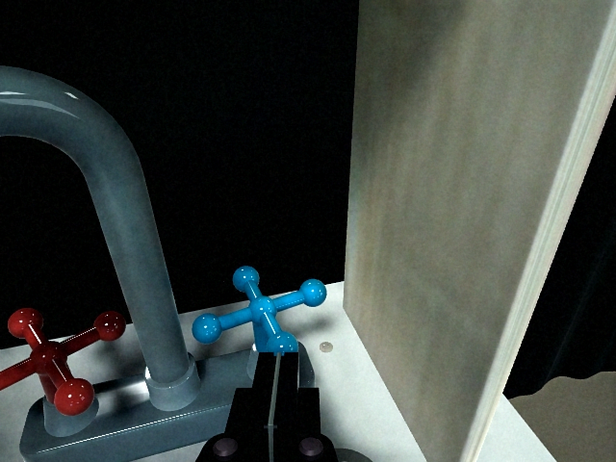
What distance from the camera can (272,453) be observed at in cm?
12.1

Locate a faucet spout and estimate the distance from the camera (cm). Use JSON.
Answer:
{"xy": [92, 152], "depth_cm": 12.6}

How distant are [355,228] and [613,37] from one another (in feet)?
0.51

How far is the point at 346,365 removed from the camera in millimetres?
238

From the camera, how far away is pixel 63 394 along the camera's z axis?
151 mm

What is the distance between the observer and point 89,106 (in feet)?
0.40

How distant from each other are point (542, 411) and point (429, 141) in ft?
3.98

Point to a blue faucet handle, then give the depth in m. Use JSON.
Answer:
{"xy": [317, 290], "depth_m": 0.194}

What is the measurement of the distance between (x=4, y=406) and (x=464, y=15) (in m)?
0.26

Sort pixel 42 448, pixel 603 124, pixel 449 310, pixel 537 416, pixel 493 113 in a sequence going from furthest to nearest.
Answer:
pixel 537 416 → pixel 42 448 → pixel 449 310 → pixel 493 113 → pixel 603 124

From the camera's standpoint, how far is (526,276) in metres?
0.12

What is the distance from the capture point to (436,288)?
0.525ft

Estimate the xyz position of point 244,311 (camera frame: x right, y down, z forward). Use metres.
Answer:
(-0.027, 0.035, 0.187)

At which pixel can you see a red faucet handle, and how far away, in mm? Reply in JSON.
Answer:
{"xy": [72, 395], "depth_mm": 151}

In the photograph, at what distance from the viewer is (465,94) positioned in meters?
0.13

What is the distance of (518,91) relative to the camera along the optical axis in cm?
10.7

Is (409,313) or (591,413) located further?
(591,413)

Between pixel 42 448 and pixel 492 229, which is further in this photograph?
pixel 42 448

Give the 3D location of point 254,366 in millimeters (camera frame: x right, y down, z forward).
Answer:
(-25, 63, 201)

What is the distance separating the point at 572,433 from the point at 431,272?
117.8 centimetres
